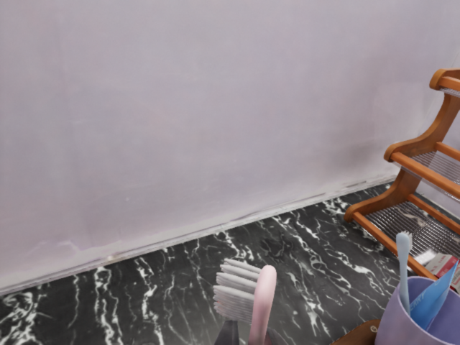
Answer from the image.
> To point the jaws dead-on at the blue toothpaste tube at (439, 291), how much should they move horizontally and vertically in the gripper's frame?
right by 19.4 centimeters, down by 13.6 centimeters
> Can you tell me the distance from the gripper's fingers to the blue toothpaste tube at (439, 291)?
about 26.4 centimeters
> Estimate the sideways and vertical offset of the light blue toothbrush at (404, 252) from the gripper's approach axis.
right by 16.8 centimeters, down by 11.4 centimeters
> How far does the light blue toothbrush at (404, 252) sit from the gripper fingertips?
about 24.8 centimeters
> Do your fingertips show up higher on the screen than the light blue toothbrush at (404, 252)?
no
